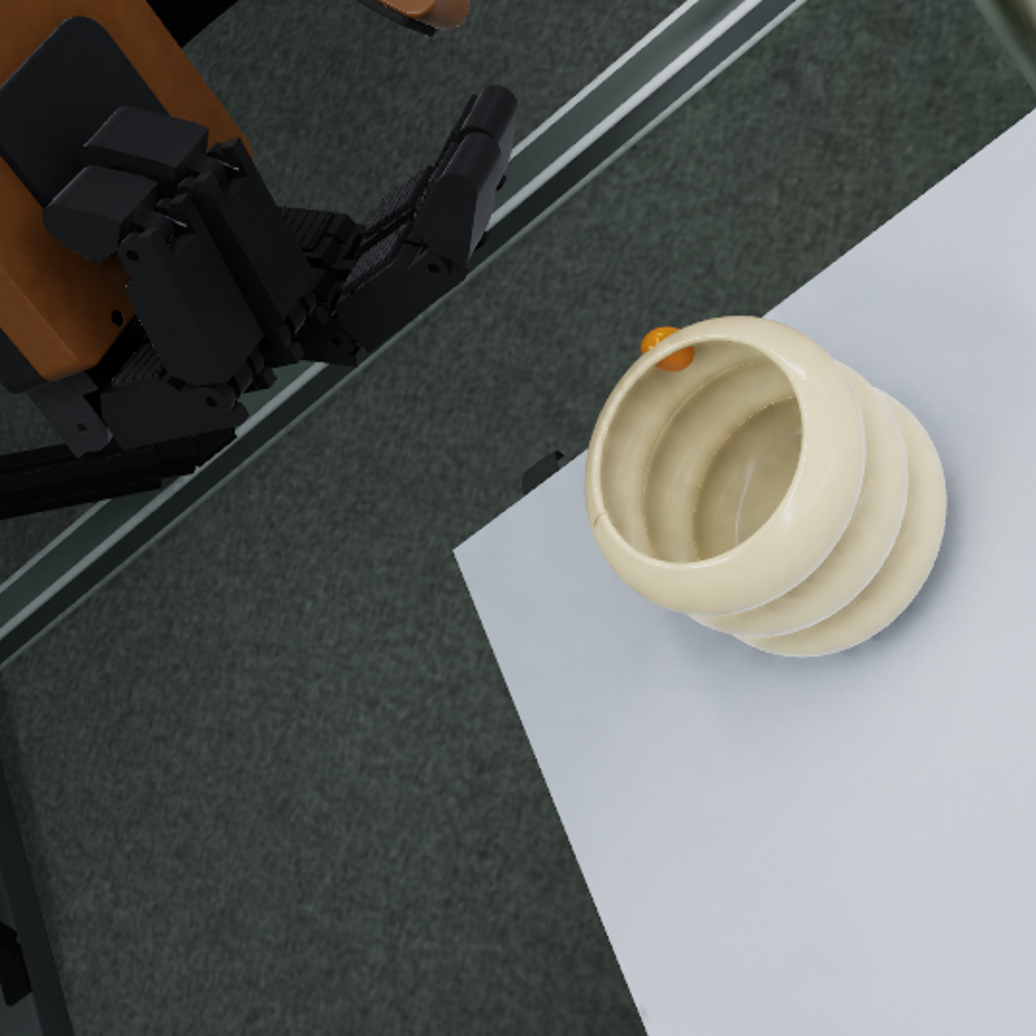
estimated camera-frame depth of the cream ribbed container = 27.6 inches.
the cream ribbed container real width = 5.1 inches.
